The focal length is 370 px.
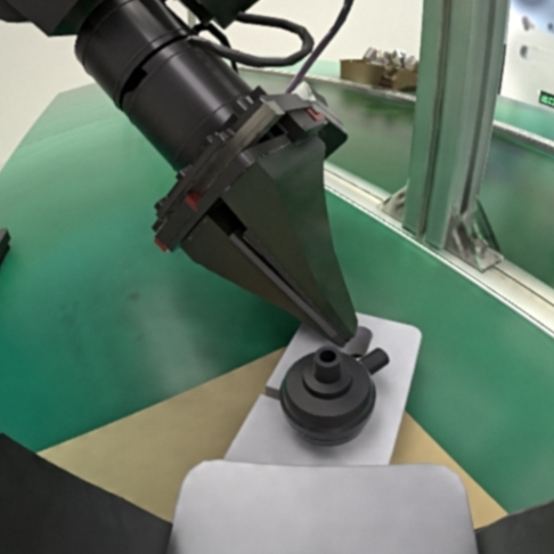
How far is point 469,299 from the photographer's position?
0.208 m

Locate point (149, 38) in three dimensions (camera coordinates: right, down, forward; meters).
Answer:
(-0.064, -0.111, 0.146)

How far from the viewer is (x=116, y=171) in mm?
442

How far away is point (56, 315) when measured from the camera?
0.227 m

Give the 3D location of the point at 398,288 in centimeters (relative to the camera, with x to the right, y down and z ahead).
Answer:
(7.5, 0.8, 22.2)

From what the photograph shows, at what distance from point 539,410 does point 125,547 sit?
0.584ft

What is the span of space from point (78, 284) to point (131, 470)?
16.1cm

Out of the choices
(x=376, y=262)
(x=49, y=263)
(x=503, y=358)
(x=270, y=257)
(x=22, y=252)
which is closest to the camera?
(x=270, y=257)

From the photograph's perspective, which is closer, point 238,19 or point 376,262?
point 238,19

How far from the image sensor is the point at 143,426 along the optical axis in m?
0.155

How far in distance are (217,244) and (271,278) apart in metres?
0.026

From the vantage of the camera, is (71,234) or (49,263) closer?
(49,263)

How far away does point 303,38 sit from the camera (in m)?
0.160

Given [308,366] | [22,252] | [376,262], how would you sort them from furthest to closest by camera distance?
[22,252], [376,262], [308,366]

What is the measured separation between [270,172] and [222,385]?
10.0cm

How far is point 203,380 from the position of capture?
0.179 m

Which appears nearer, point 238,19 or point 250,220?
point 250,220

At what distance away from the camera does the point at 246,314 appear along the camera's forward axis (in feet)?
0.707

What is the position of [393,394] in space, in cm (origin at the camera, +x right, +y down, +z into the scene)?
(4.5, 4.6, 13.6)

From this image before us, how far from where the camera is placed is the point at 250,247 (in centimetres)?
14.9

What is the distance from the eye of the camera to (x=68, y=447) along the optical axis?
0.146 m

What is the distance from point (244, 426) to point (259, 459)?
0.015 meters

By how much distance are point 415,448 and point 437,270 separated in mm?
134
